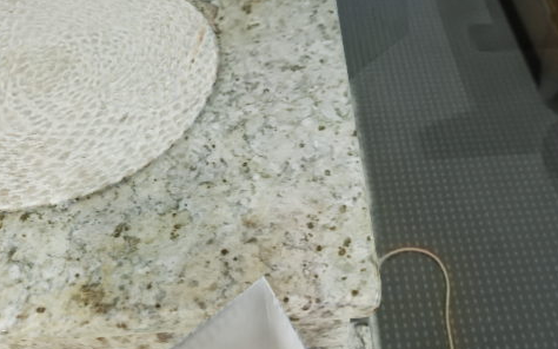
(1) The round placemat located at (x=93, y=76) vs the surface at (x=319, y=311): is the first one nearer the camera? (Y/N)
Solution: N
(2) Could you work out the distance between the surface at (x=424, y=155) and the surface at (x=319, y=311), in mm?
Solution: 1428 millimeters
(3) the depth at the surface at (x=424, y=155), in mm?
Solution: 1796 millimeters
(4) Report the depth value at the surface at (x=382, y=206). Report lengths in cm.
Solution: 167.9 centimeters
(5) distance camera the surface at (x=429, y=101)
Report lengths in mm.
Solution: 1947 millimeters
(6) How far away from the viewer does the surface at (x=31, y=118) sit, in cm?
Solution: 60.2 centimeters
